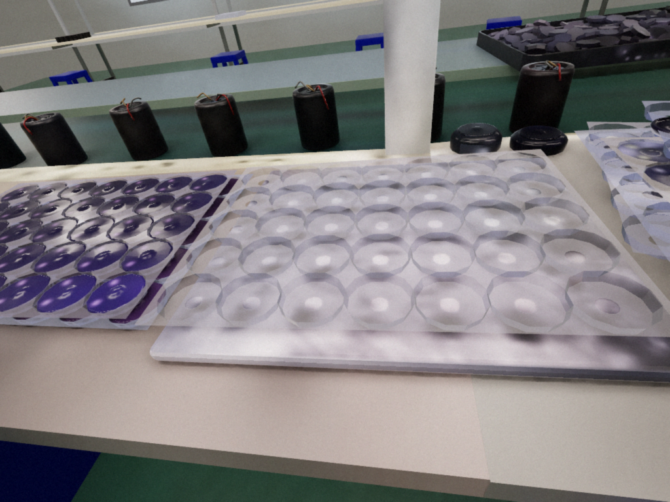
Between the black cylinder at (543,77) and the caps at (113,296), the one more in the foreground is the caps.
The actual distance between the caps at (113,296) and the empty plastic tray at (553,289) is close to 316 mm.
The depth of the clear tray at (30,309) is 264 mm.
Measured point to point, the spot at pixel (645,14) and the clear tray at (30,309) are 1278 mm apart.
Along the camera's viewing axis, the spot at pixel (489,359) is 188 mm out.
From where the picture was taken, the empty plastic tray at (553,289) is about 216 mm away.
